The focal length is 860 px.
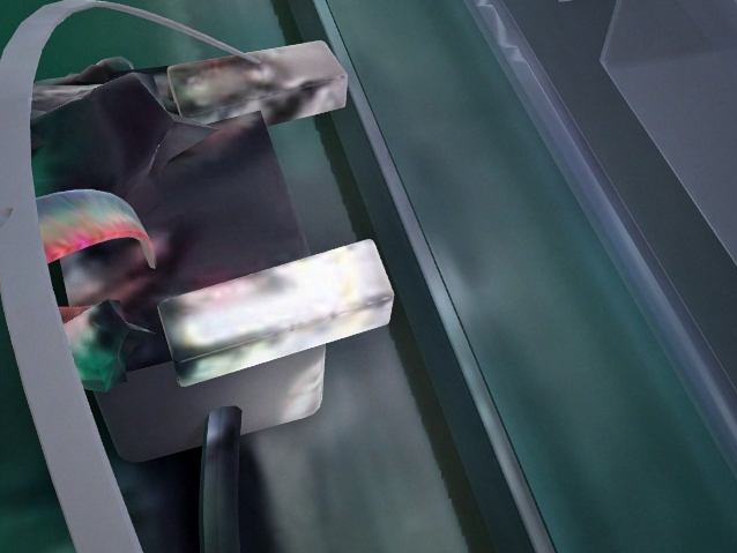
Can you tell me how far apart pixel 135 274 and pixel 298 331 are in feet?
0.089

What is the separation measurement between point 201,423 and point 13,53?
0.064 meters

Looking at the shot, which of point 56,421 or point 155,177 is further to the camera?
point 155,177

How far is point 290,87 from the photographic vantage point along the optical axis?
0.156 metres

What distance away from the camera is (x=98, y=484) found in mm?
71

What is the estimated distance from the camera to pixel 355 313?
0.431 feet

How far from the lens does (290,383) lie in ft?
0.465

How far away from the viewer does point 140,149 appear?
0.452ft

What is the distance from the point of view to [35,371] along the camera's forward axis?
0.261 feet

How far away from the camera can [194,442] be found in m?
0.147

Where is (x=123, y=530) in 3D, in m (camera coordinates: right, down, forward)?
(-0.019, 0.020, 0.068)

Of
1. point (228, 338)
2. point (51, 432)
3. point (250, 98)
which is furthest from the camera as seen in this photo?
point (250, 98)

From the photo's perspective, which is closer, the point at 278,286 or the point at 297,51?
the point at 278,286

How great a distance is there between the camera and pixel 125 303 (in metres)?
0.130

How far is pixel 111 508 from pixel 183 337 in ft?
0.187

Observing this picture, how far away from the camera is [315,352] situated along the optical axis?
0.449ft

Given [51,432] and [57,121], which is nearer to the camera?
[51,432]

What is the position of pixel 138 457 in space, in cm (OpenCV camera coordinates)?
(-3.9, 3.1, 14.5)

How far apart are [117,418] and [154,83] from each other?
0.057 meters

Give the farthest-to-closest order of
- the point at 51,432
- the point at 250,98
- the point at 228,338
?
the point at 250,98 → the point at 228,338 → the point at 51,432

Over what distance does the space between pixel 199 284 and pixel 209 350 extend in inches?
0.51

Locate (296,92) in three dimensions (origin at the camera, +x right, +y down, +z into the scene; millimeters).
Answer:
(-13, -33, 156)

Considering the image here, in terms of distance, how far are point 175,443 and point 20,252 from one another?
0.209ft
